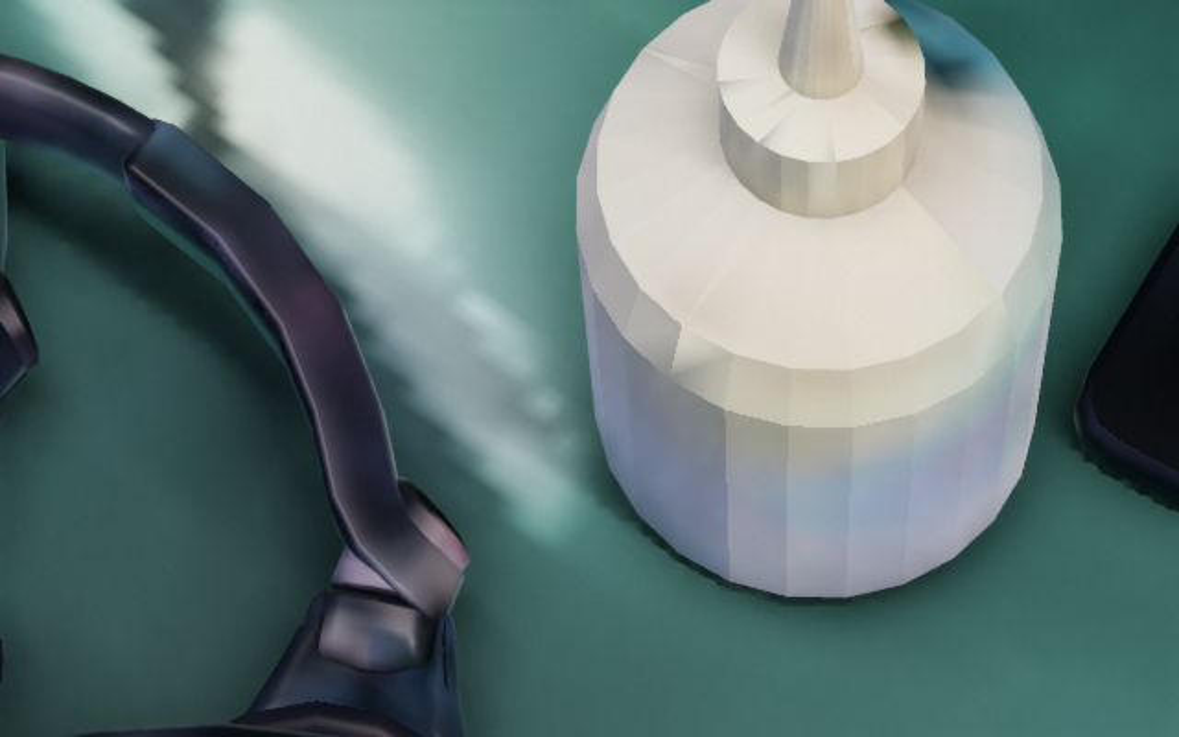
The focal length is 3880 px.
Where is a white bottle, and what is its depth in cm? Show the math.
Pixel: (824, 415)
Endpoints: (584, 298), (1053, 298)
Size in the image = 1053 - 584 = 469 px
Actual size ~ 5.8 cm
Depth = focal length * actual size / size in the image = 3880 * 5.8 / 469 = 48.0 cm
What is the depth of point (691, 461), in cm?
49.7
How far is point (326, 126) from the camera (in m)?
0.56
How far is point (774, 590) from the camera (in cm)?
52.5
